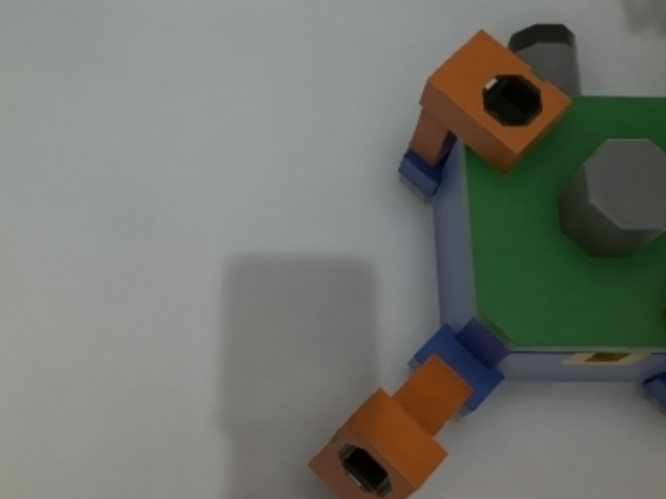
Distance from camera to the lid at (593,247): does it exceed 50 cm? nope
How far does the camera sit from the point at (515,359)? 22.3 cm
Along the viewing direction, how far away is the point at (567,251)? 21.8 cm
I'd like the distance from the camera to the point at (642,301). 21.5 cm
